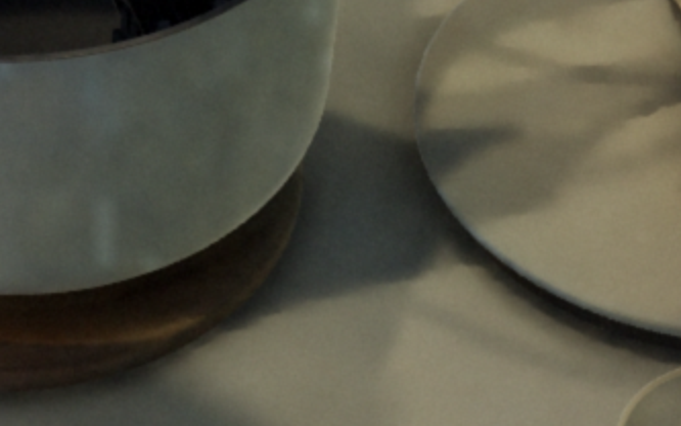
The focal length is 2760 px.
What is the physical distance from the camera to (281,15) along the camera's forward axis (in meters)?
0.794

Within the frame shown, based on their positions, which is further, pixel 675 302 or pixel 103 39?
pixel 103 39

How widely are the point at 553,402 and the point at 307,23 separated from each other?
0.448ft

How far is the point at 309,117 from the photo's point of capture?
85.0 cm

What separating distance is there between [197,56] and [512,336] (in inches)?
5.80

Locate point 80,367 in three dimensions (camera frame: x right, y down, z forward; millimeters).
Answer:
(-78, 46, 826)

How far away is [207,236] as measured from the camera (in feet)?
2.728

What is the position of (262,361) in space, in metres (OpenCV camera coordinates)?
(-0.024, 0.045, 0.842)

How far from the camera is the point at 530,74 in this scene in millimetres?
917

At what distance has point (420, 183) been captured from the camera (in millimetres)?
902

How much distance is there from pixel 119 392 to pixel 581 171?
16.7 centimetres

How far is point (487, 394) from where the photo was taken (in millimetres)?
836

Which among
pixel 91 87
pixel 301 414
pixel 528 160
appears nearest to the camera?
pixel 91 87

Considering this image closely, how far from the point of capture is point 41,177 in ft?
2.568

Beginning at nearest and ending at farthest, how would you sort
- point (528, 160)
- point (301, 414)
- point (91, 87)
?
point (91, 87), point (301, 414), point (528, 160)

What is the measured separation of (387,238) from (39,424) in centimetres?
13.4

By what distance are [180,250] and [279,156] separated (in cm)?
4.2

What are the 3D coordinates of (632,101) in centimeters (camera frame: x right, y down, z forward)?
(9.6, -3.7, 90.7)

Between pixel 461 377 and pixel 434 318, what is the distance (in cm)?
2.6

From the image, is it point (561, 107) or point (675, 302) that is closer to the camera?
point (675, 302)

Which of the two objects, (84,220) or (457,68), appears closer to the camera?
(84,220)

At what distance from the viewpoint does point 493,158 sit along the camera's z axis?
88.7 centimetres

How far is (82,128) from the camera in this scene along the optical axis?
773 millimetres
